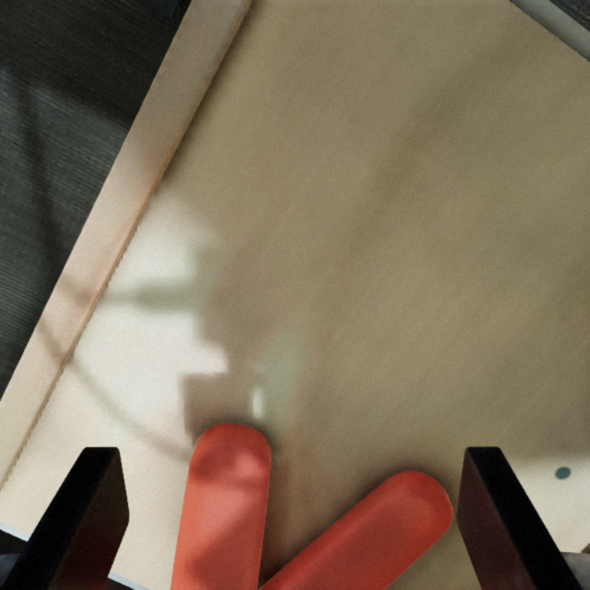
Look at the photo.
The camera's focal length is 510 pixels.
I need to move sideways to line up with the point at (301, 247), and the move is 0.004 m to the right.
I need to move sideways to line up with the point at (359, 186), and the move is 0.027 m to the right.
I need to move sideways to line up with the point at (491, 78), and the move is 0.075 m to the right.
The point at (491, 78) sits 0.193 m from the camera.
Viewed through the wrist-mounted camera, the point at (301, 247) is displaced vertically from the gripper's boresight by 0.022 m up.
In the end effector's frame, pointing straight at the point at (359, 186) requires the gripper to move up.
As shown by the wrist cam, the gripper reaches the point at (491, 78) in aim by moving up.
